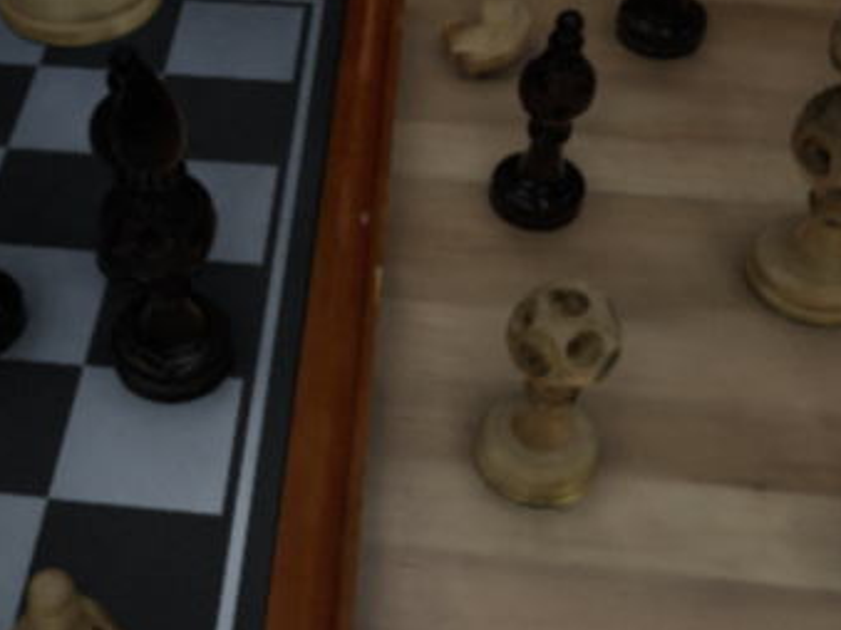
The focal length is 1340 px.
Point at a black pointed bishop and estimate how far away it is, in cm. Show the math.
Pixel: (169, 214)
Edges: (101, 239), (218, 224)
Span in the image = √((218 - 101)² + (239 - 224)²) = 118 px
Physical span ≈ 2.6 cm
Distance from the camera = focal length · physical span / span in the image = 1340 · 2.6 / 118 = 29.5 cm
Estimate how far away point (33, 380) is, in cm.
32.7
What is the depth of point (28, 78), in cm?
41.2
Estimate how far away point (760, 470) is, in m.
0.331
